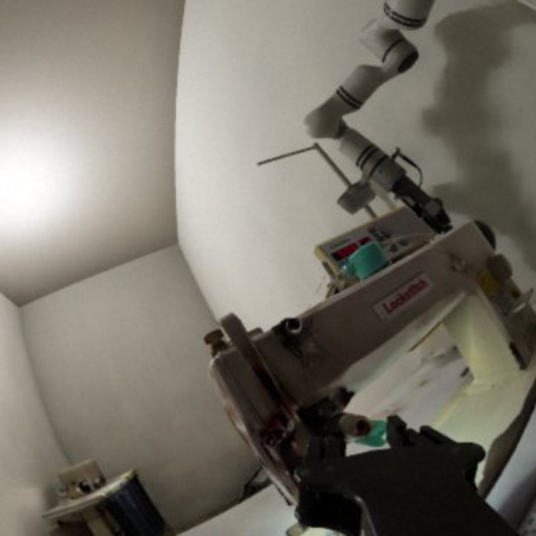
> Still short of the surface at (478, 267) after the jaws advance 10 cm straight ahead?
Yes
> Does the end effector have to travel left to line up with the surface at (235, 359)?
Yes
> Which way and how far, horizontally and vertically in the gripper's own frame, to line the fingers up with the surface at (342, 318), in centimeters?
left by 0.3, up by 7.2
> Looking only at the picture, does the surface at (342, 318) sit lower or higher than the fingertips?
Higher
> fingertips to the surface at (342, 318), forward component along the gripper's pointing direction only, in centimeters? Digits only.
7.1
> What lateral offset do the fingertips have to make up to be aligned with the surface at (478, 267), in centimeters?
right by 21.0
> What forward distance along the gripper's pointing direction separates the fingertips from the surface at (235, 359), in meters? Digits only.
0.032
